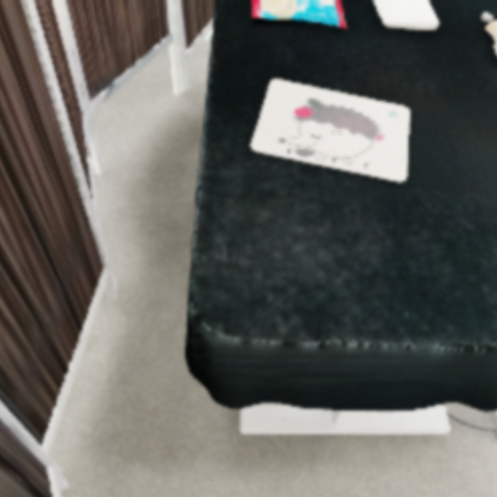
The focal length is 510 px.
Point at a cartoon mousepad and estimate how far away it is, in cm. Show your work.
Position in the image: (377, 135)
Opposite edges: (262, 114), (408, 145)
Size in the image = sqrt((408 - 262)^2 + (145 - 114)^2) = 149 px
Real size ≈ 25.6 cm
Distance from the camera = focal length * real size / size in the image = 510 * 25.6 / 149 = 87.6 cm
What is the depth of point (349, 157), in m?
0.844
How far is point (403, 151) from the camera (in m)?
0.873
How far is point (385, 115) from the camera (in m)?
0.924
